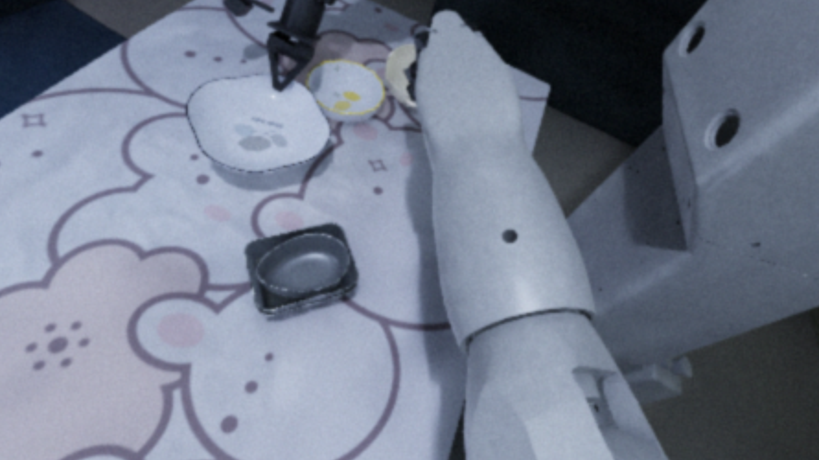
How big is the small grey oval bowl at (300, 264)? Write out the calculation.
Actual size ≈ 11.7 cm
Edges: (257, 265), (347, 265)
Apparent size = 347 - 257 = 90 px
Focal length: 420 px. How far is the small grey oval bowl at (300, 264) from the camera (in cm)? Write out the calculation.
Distance = focal length * actual size / apparent size = 420 * 11.7 / 90 = 54.6 cm
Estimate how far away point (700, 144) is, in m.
0.325
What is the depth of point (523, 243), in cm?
27.2
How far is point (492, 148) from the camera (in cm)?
33.0
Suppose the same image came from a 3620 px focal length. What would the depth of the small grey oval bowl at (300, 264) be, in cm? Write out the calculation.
Distance = focal length * actual size / apparent size = 3620 * 11.7 / 90 = 470.6 cm
